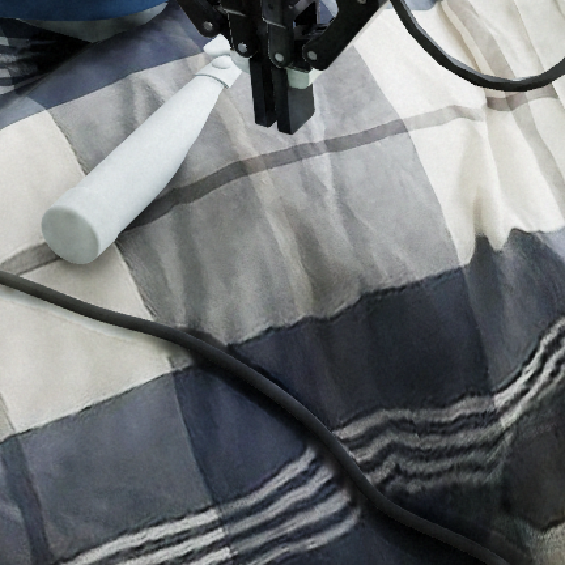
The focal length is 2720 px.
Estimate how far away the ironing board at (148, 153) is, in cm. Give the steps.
Physical size ≈ 2.8 cm
Edge pixels: (129, 135), (172, 176)
Apparent size = sqrt((172 - 129)^2 + (176 - 135)^2) = 59 px
Distance from the camera = focal length * physical size / apparent size = 2720 * 2.8 / 59 = 129.1 cm
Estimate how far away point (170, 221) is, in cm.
124.0
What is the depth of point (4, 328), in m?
1.203
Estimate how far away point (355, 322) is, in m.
1.241
